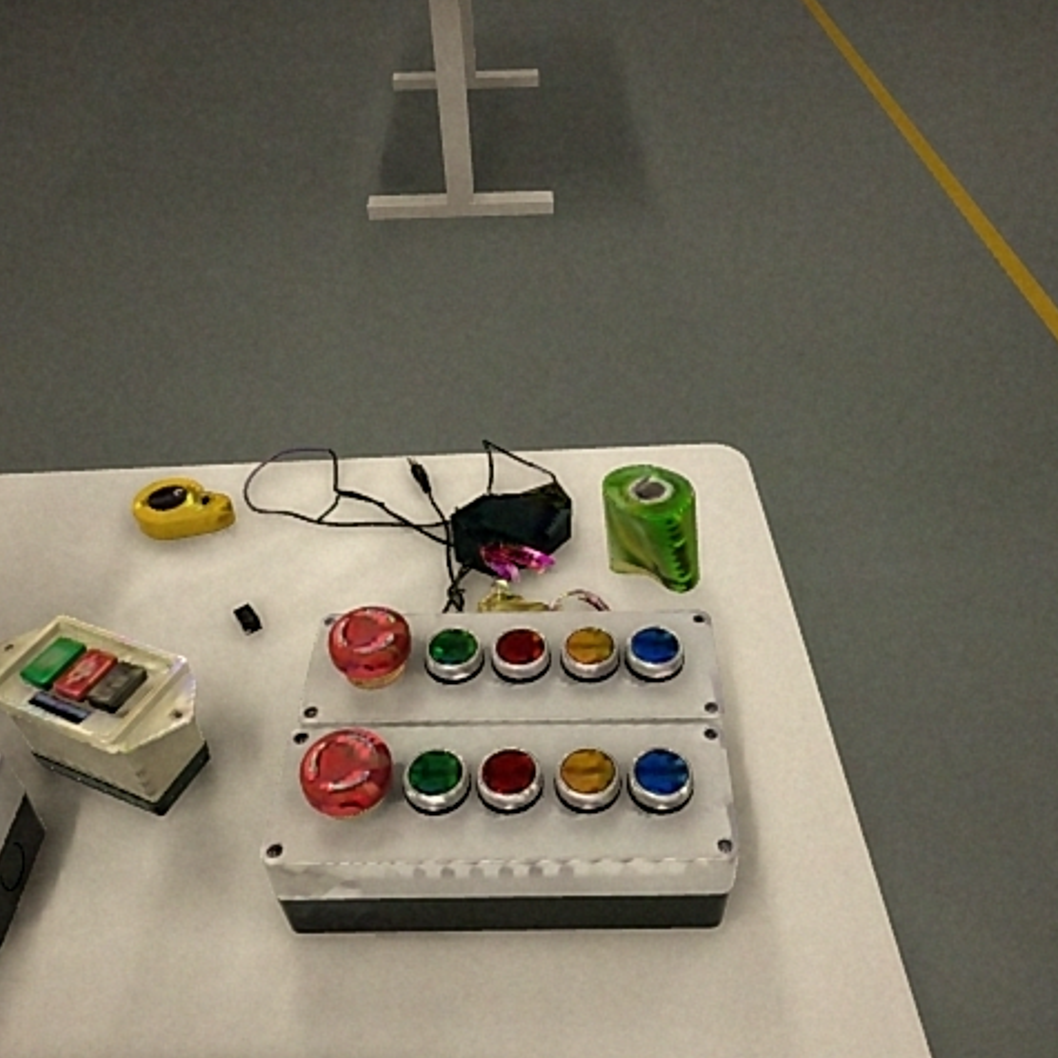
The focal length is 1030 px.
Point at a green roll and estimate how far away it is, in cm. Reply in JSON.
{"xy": [659, 498], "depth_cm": 60.0}
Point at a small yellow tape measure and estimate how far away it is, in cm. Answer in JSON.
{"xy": [163, 505], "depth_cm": 67.2}
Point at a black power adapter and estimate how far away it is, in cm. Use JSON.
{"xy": [536, 530], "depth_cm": 64.9}
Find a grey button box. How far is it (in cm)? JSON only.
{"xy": [423, 816], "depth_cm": 44.7}
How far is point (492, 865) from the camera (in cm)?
43.4
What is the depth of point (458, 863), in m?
0.432
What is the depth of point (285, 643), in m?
0.608
